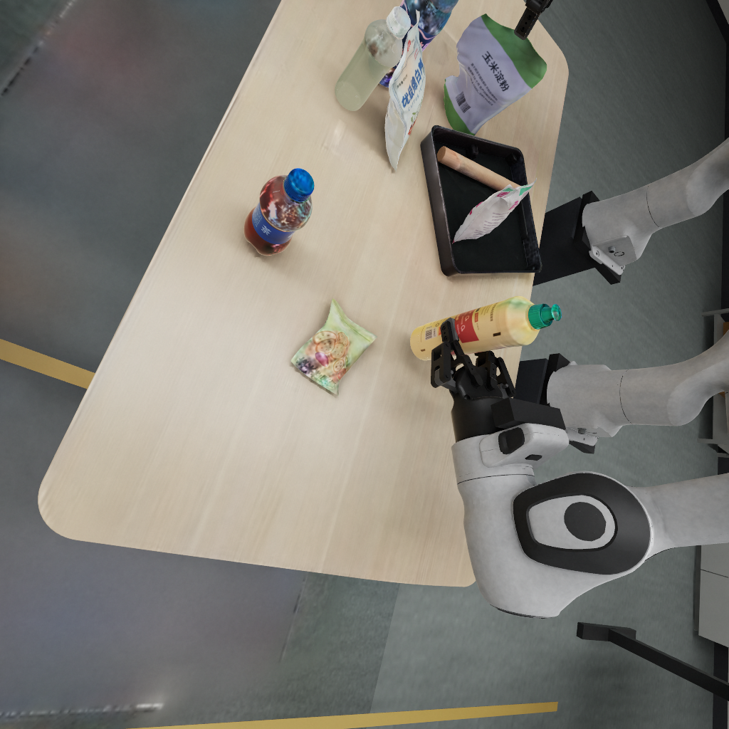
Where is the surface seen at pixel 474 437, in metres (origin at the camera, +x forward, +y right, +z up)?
(0.426, 0.127, -0.084)

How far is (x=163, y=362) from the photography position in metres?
0.452

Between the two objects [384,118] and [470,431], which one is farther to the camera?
[384,118]

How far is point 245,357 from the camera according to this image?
0.504 meters

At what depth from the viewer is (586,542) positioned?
0.325 metres

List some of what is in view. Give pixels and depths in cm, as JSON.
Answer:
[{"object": "yellow bottle", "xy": [503, 326], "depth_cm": 43.7}, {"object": "drink bottle", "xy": [270, 218], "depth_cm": 43.0}, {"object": "green snack bag", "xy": [347, 339], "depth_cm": 56.3}]

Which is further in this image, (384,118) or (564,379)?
(564,379)

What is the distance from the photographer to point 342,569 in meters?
0.549

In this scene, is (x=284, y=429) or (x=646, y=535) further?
(x=284, y=429)

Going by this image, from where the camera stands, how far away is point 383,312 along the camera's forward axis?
0.632 meters

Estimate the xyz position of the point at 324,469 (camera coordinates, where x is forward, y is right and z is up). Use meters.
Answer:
(0.549, -0.060, -0.156)

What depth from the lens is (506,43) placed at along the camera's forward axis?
2.029 ft

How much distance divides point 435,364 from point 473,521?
0.188 meters

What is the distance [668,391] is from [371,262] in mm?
566

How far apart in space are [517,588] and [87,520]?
0.451m

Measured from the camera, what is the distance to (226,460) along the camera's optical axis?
480mm

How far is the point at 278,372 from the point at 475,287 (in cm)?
45.1

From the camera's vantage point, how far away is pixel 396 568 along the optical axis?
0.598m
